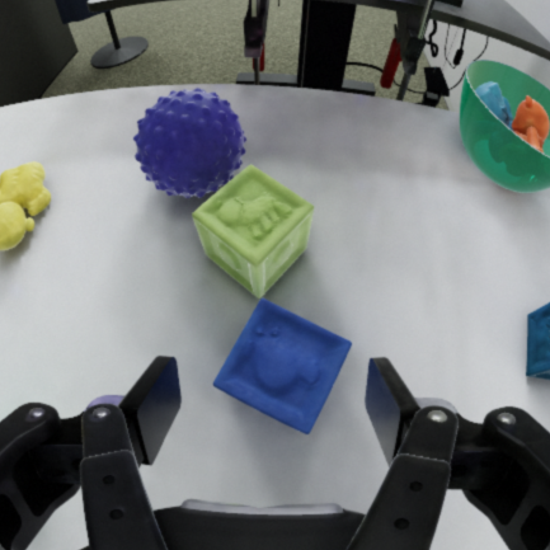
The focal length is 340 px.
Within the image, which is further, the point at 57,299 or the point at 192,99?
the point at 57,299

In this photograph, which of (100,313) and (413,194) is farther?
(413,194)

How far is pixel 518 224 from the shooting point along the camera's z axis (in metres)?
0.269

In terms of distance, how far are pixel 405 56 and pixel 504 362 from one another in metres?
0.329

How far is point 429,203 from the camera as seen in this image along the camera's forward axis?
10.77 inches

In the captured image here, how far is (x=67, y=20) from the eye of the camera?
1111mm

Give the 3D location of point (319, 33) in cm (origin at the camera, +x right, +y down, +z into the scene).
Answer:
(5.9, -32.4, 37.5)

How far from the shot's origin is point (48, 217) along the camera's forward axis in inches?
10.36

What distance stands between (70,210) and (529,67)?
46.98 inches

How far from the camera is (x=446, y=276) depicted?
0.806ft

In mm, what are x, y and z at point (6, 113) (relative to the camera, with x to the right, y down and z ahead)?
(-379, -220, 335)

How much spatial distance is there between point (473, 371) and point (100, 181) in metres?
0.351

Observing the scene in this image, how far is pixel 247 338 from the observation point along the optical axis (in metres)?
0.171

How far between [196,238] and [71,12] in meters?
1.726

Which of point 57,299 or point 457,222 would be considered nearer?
point 57,299

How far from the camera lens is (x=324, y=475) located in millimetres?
189

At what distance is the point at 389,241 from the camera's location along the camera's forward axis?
25.7cm
